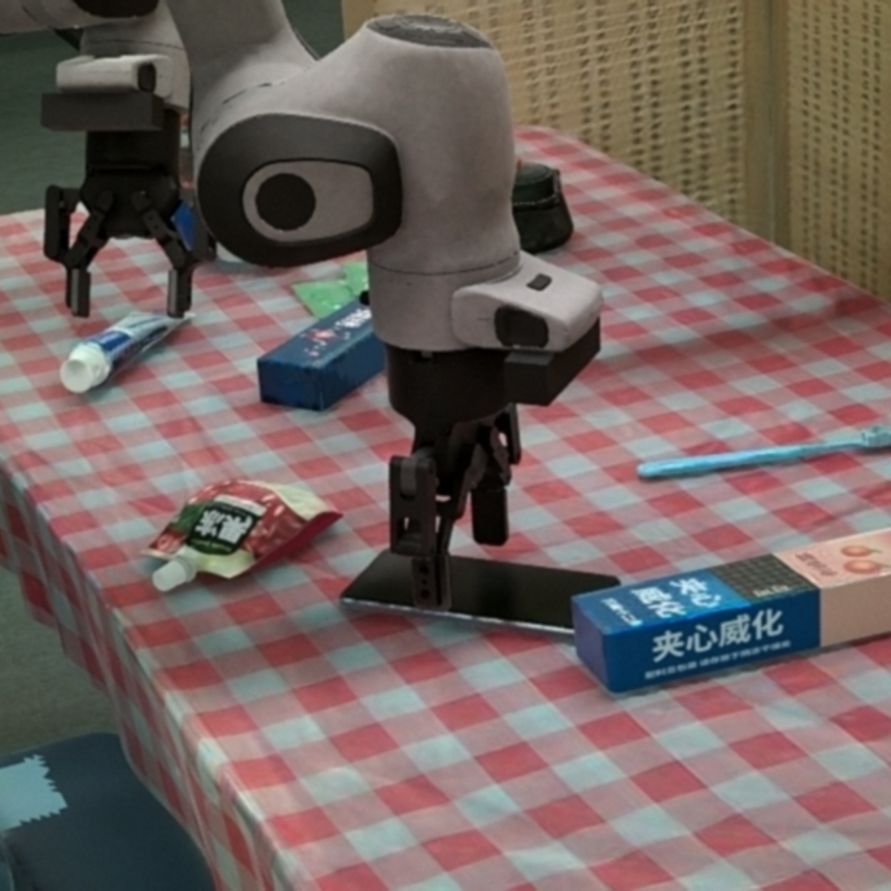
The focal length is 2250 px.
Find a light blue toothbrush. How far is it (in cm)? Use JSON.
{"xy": [873, 436], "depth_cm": 154.2}
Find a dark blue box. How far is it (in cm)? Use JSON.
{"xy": [313, 384], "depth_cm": 165.3}
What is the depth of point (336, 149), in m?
1.200
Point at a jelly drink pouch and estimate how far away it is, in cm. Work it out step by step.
Location: (271, 514)
Endpoints: (153, 556), (320, 496)
Apparent span = √((320 − 153)² + (556 − 496)²) = 177 px
Real span ≈ 11.7 cm
Distance from the camera = focal length × real span ÷ apparent span = 2250 × 11.7 ÷ 177 = 148.7 cm
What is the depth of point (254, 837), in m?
1.165
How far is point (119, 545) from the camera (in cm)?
147.6
